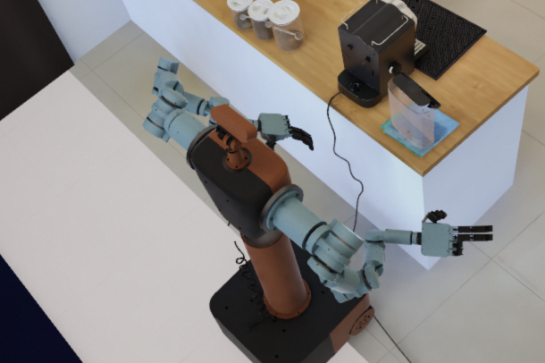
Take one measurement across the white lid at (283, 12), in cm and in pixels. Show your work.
Physical size ≈ 12.0 cm
Edges: (268, 12), (299, 12)
Size in the image = 299 - 268 = 31 px
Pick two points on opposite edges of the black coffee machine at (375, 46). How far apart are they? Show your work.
Physical size ≈ 38.1 cm
Edges: (337, 81), (413, 12)
Size in the image = √((413 - 337)² + (81 - 12)²) = 103 px
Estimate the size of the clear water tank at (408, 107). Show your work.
Physical size ≈ 21.2 cm
Edges: (387, 90), (434, 130)
Size in the image = √((434 - 387)² + (130 - 90)²) = 62 px
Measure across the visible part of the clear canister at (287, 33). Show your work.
Physical size ≈ 11.3 cm
Edges: (274, 36), (302, 30)
Size in the image = √((302 - 274)² + (36 - 30)²) = 29 px
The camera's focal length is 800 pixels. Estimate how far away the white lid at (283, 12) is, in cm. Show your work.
Depth = focal length · physical size / size in the image = 800 · 12.0 / 31 = 309.7 cm
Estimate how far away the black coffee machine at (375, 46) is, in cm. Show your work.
Depth = focal length · physical size / size in the image = 800 · 38.1 / 103 = 295.9 cm
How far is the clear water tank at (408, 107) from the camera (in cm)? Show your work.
Depth = focal length · physical size / size in the image = 800 · 21.2 / 62 = 273.5 cm
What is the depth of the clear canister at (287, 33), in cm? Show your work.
Depth = focal length · physical size / size in the image = 800 · 11.3 / 29 = 311.7 cm
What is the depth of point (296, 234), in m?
2.301
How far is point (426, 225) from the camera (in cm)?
261.8
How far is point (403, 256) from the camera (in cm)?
352.5
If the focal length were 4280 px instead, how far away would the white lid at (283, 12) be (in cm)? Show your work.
Depth = focal length · physical size / size in the image = 4280 · 12.0 / 31 = 1656.8 cm
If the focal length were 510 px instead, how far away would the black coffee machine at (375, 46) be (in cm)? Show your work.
Depth = focal length · physical size / size in the image = 510 · 38.1 / 103 = 188.7 cm
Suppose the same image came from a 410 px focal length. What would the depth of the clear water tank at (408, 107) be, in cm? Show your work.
Depth = focal length · physical size / size in the image = 410 · 21.2 / 62 = 140.2 cm
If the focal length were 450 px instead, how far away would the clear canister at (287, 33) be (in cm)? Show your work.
Depth = focal length · physical size / size in the image = 450 · 11.3 / 29 = 175.3 cm
